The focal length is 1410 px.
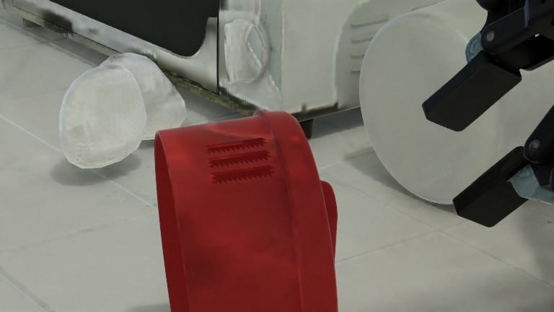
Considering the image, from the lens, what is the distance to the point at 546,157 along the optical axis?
517 millimetres

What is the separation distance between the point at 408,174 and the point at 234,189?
28.9 cm

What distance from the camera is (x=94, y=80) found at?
80.7 cm

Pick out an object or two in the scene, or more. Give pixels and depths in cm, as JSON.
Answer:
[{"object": "red plastic container", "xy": [249, 248], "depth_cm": 54.0}]

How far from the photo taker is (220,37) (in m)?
0.912

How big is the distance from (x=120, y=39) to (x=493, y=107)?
1.132 feet

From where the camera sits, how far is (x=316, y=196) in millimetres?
548

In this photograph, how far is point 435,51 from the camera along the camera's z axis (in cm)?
77.9

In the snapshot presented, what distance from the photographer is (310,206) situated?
545mm

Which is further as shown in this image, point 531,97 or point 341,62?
point 341,62

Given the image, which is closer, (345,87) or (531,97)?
(531,97)

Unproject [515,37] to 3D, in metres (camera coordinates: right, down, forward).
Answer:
(0.092, -0.046, 0.545)

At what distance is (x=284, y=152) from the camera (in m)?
0.558

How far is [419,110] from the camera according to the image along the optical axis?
0.801 metres

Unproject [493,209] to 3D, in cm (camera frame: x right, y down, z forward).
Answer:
(8.4, 2.1, 54.7)

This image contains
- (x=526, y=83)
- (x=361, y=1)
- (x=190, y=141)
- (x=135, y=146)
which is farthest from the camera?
(x=361, y=1)

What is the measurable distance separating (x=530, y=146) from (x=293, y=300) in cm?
10.8
